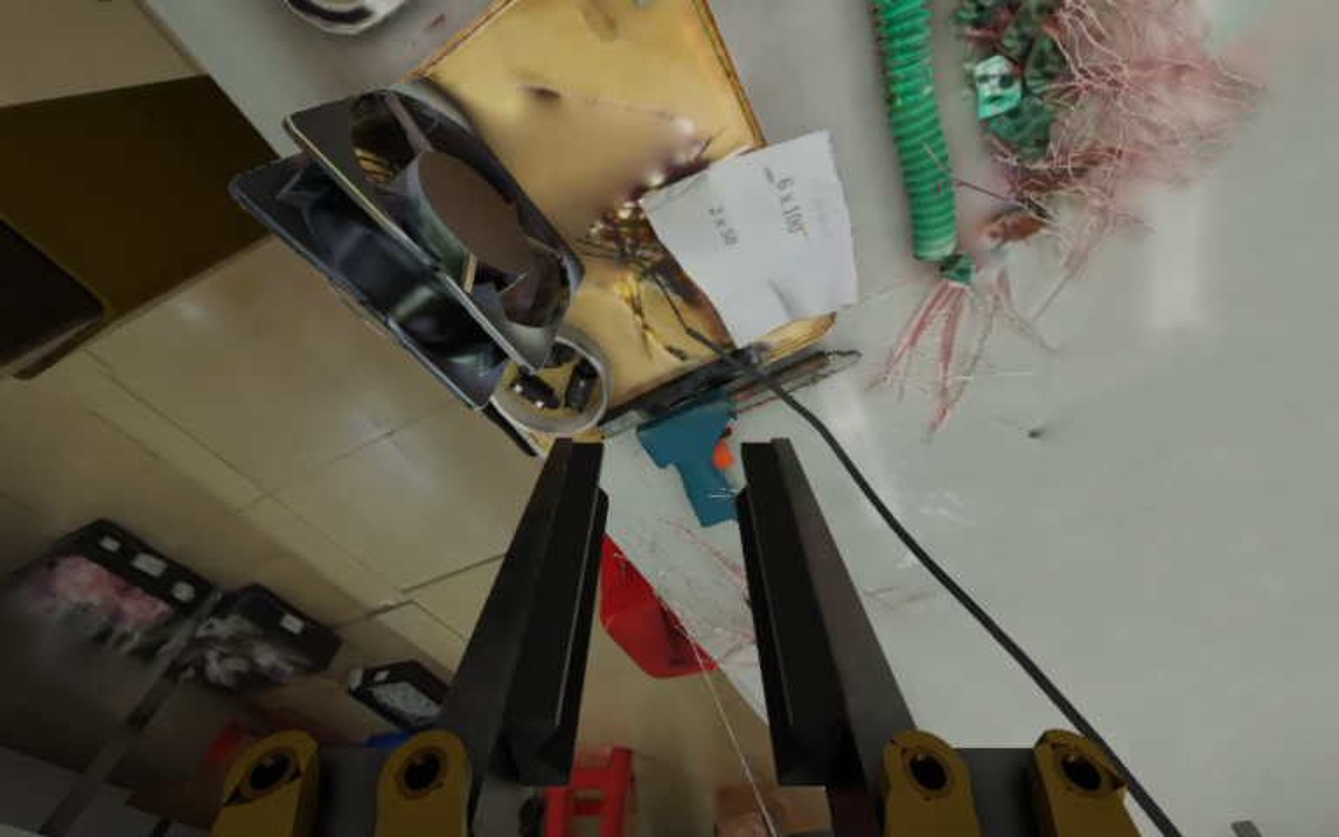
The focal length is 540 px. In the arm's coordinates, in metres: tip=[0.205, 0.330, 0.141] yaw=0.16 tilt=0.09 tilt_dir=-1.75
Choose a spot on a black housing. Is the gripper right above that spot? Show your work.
Black housing: pixel (539, 389)
Going straight down, the gripper lands at: (681, 218)
Gap right in the image ≈ -0.095 m
Gap up in the image ≈ -0.115 m
Image right, in the arm's axes = (cos(yaw), sin(yaw)) = (cos(0.16), sin(0.16)) = (0.987, 0.159)
Image up, in the arm's axes = (-sin(yaw), cos(yaw)) = (-0.159, 0.987)
Move = gap right × image right + gap up × image up = -0.095 × (0.987, 0.159) + (-0.115) × (-0.159, 0.987) = (-0.075, -0.129) m
Goal = tip + move = (0.205, 0.330) + (-0.075, -0.129) = (0.130, 0.201) m
Length of the move = √((-0.075)² + (-0.129)²) = 0.149 m
Lined up (within 0.02 m)? 0.149 ≥ 0.02, so no
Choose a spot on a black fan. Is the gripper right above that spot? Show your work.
Black fan: pixel (443, 255)
Going straight down, the gripper lands at: (681, 218)
Gap right in the image ≈ -0.099 m
Gap up in the image ≈ 0.010 m (as if seen from straight overhead; perspective puts the point's pixel below the landing spot)
Image right, in the arm's axes = (cos(yaw), sin(yaw)) = (cos(0.16), sin(0.16)) = (0.987, 0.159)
Image up, in the arm's axes = (-sin(yaw), cos(yaw)) = (-0.159, 0.987)
Move = gap right × image right + gap up × image up = -0.099 × (0.987, 0.159) + 0.010 × (-0.159, 0.987) = (-0.099, -0.006) m
Goal = tip + move = (0.205, 0.330) + (-0.099, -0.006) = (0.106, 0.324) m
Length of the move = √((-0.099)² + (-0.006)²) = 0.099 m
Lined up (within 0.02 m)? 0.099 ≥ 0.02, so no
